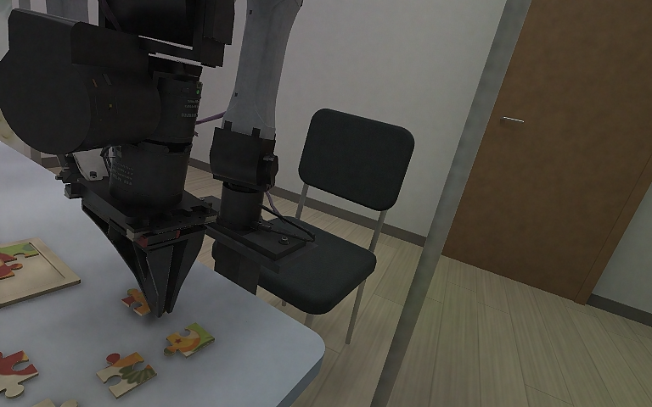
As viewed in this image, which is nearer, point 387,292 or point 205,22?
point 205,22

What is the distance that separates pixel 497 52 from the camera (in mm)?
338

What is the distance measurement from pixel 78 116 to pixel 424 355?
5.051 ft

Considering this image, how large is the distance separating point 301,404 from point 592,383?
4.333ft

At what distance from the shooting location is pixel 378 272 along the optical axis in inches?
80.10

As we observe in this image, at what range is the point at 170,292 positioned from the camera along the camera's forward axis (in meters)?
0.307

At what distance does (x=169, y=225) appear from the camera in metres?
0.269

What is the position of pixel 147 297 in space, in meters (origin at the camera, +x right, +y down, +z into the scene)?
(-0.161, 0.084, 0.304)

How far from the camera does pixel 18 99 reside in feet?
0.588

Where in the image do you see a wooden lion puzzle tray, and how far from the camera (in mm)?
(37, 275), 335 mm

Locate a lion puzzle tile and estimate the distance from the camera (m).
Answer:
[138, 297], 0.321 m

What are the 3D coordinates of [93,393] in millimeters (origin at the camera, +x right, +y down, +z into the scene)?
(-164, 135, 239)

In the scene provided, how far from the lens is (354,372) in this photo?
4.163 feet

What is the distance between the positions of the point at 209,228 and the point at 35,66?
0.348 metres

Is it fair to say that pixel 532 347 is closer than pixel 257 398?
No

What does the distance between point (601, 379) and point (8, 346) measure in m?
2.077

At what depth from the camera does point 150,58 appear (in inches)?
9.41

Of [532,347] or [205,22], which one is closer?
[205,22]

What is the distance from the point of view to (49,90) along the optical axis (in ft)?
0.573

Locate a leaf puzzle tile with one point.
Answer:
[127,380]
